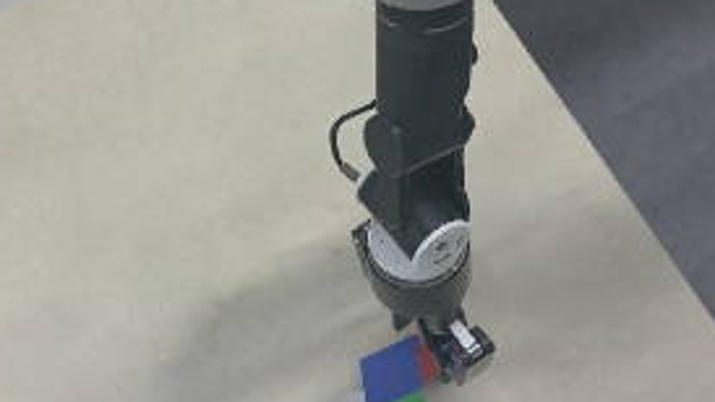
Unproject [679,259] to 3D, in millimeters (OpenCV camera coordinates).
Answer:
(291, 53, 5532)

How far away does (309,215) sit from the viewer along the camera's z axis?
179.82 inches

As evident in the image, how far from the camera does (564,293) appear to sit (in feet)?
14.847

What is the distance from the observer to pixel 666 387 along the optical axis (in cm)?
448.6

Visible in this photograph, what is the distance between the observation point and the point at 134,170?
4.593 meters

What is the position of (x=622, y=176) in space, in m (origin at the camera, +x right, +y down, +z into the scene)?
(0.241, -0.023, 5.573)

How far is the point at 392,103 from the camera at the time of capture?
421.5 centimetres

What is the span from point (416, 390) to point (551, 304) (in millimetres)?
123

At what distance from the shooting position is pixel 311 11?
464.5cm

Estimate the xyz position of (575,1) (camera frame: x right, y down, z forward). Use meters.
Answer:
(0.201, -0.184, 5.657)

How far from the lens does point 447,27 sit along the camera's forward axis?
4.179 metres

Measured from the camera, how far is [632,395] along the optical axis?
4.485 m

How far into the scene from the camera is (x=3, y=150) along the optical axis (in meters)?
4.608
